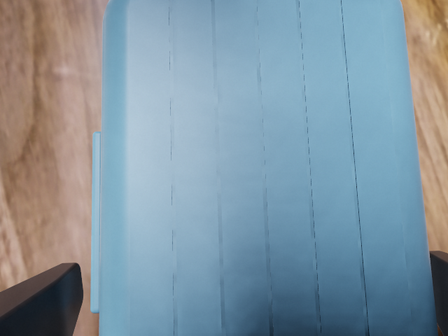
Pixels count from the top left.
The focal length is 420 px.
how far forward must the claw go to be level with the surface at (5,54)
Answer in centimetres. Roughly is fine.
5 centimetres.
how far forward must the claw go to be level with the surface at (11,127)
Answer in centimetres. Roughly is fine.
4 centimetres.
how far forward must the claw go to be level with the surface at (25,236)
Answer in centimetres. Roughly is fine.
3 centimetres.
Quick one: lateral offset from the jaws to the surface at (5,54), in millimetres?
Left 80 millimetres.
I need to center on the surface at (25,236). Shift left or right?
Left.
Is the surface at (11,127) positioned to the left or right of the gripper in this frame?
Left.
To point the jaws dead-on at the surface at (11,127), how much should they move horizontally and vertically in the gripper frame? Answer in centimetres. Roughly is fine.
Left 8 centimetres; up 3 centimetres.
